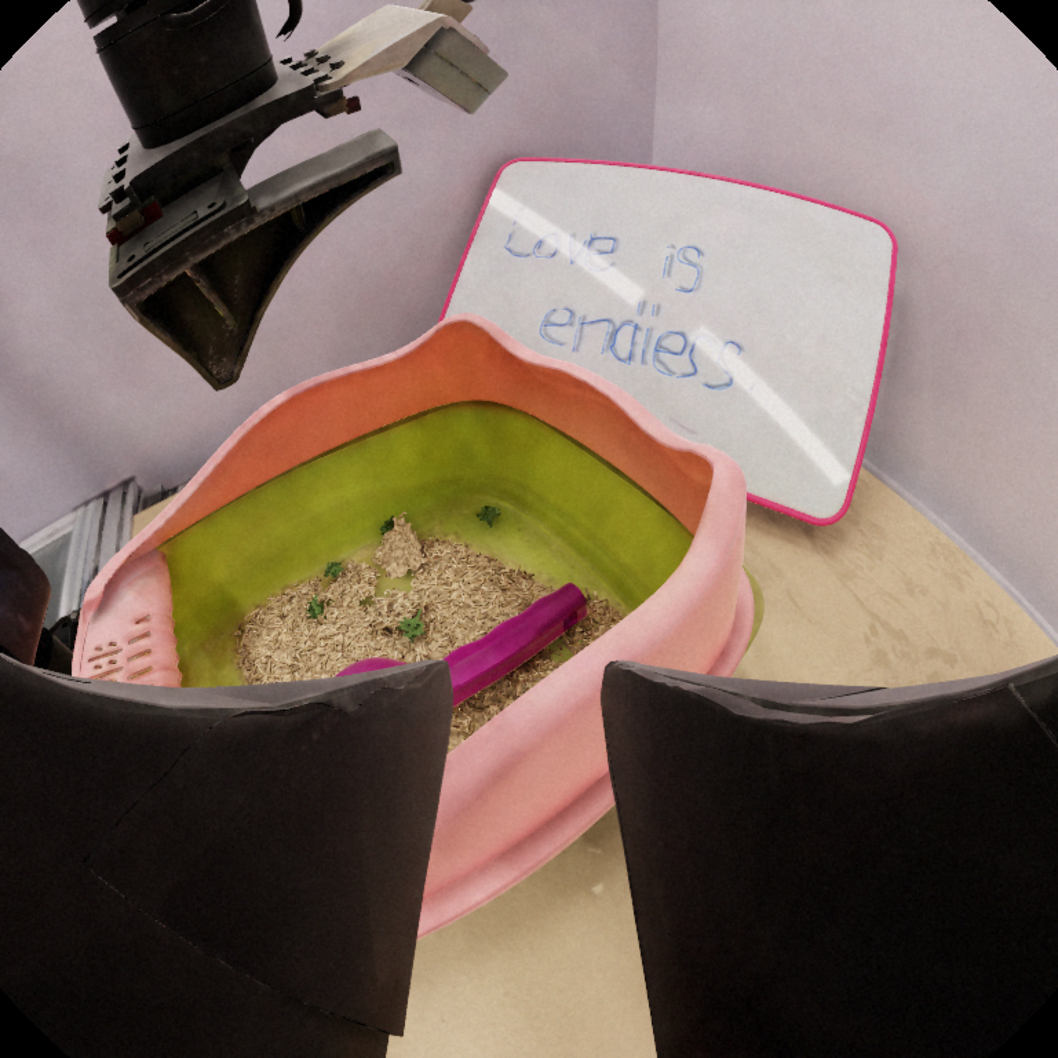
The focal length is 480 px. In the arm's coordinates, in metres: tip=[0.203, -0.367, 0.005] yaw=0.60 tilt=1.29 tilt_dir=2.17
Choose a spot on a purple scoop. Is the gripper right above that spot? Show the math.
Purple scoop: pixel (466, 666)
Spot straight below the gripper: (528, 734)
Error right in the image ≈ -0.034 m
Error up in the image ≈ 0.076 m
Image right, in the arm's axes = (cos(yaw), sin(yaw)) = (cos(0.60), sin(0.60)) = (0.825, 0.565)
Image up, in the arm's axes = (-sin(yaw), cos(yaw)) = (-0.565, 0.825)
Move = error right × image right + error up × image up = -0.034 × (0.825, 0.565) + 0.076 × (-0.565, 0.825) = (-0.071, 0.043) m
Goal = tip + move = (0.203, -0.367) + (-0.071, 0.043) = (0.132, -0.324) m
Distance to move = √((-0.071)² + 0.043²) = 0.083 m
Lined up (within 0.02 m)? 0.083 ≥ 0.02, so no
